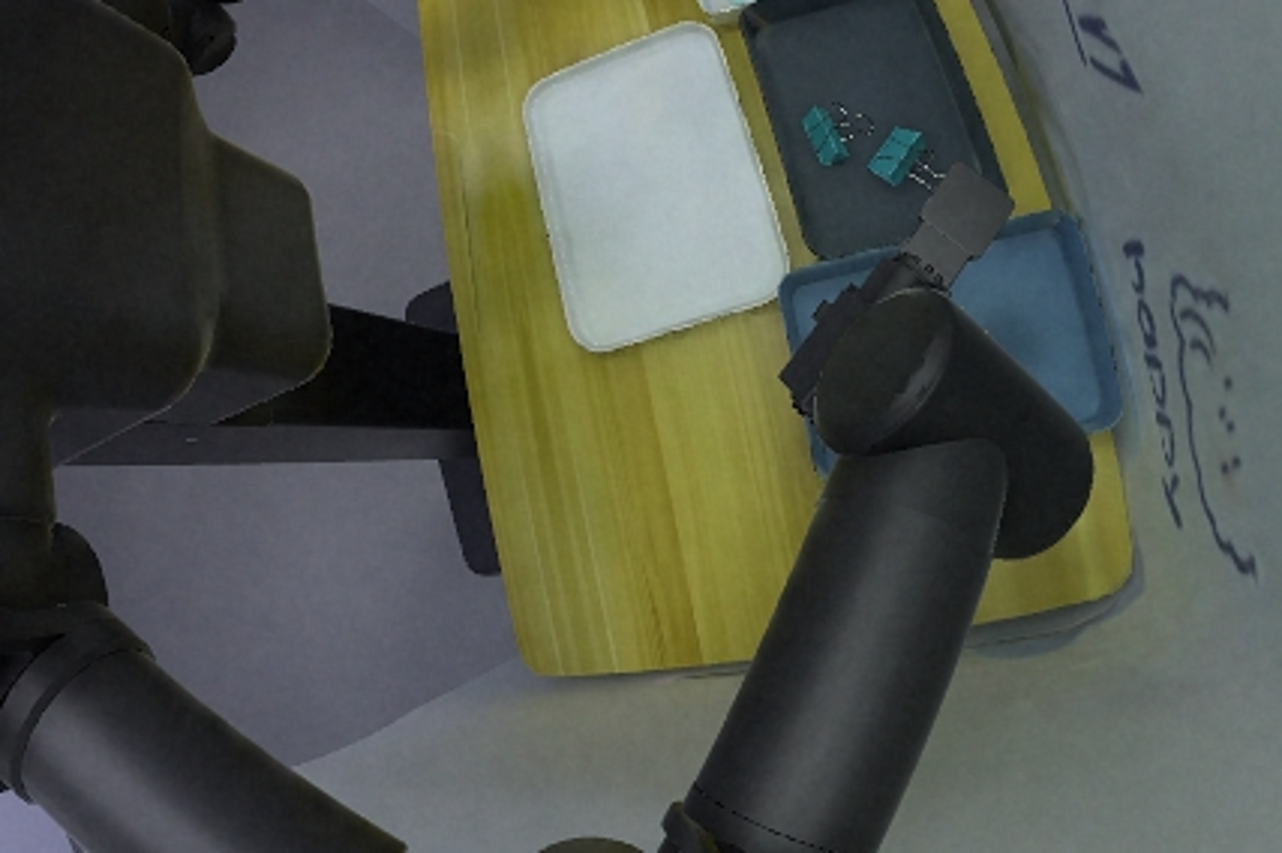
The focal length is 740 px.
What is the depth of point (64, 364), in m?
0.275
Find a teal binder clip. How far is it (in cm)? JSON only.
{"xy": [890, 169], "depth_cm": 60.6}
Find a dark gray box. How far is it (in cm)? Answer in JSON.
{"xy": [881, 52], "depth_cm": 63.3}
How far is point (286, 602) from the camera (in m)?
1.792
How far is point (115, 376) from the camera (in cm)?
30.7
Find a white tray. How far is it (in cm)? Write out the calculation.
Location: (665, 244)
Opposite edges: (543, 217), (756, 153)
Apparent size = √((756 - 543)² + (217 - 153)²) = 222 px
Real size ≈ 22.1 cm
Distance from the camera = focal length · real size / apparent size = 740 · 22.1 / 222 = 73.7 cm
